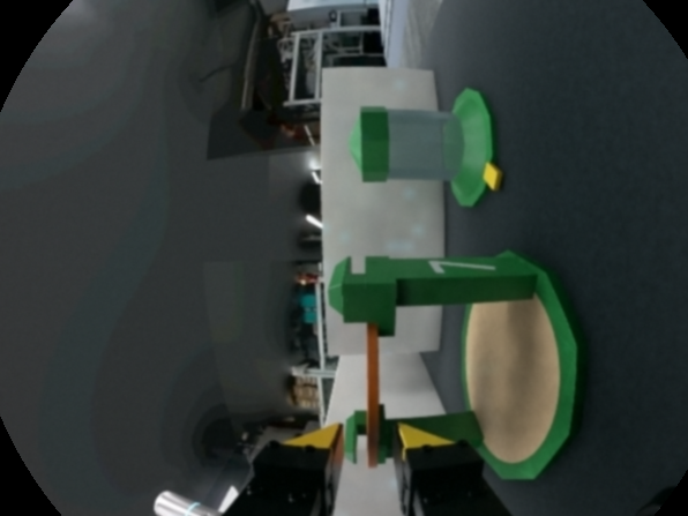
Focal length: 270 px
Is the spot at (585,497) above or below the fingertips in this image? The spot at (585,497) appears below the fingertips in the image.
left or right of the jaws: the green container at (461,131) I'd say right.
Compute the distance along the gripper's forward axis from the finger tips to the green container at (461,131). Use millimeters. Approximately 44 millimeters.
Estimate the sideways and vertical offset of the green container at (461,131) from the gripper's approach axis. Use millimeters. Aligning the claw with the green container at (461,131) in the gripper's own frame takes 72 millimeters to the right and 195 millimeters up.
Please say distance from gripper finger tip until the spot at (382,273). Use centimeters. Estimated at 7.9 centimeters.
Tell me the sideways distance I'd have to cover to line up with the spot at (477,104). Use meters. 0.085 meters to the right to line up with the spot at (477,104).
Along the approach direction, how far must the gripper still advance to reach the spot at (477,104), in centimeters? It's 3.0 centimeters.
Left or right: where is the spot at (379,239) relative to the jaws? Should be right.
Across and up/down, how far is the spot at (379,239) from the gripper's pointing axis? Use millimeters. The in-plane displacement from the gripper axis to the spot at (379,239) amounts to 10 millimeters to the right and 146 millimeters up.
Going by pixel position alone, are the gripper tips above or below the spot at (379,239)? In the camera image, the gripper tips are below the spot at (379,239).
